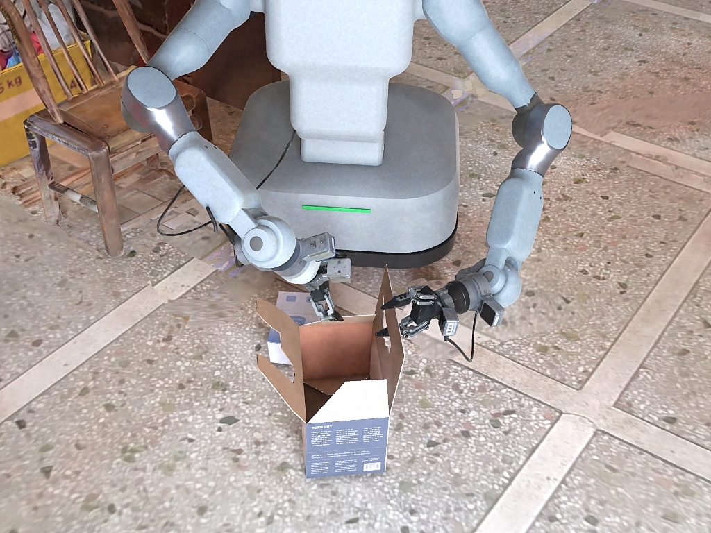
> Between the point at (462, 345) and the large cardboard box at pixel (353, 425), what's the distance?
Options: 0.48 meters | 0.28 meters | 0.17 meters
0.48 meters
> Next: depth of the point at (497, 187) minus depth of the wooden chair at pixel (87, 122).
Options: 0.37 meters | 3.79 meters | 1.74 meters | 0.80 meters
0.37 meters
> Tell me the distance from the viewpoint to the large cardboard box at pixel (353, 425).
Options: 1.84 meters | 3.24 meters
1.84 meters
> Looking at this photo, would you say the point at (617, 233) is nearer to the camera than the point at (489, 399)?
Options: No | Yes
No
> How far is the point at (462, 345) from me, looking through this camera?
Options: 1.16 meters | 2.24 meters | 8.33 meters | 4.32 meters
2.24 meters
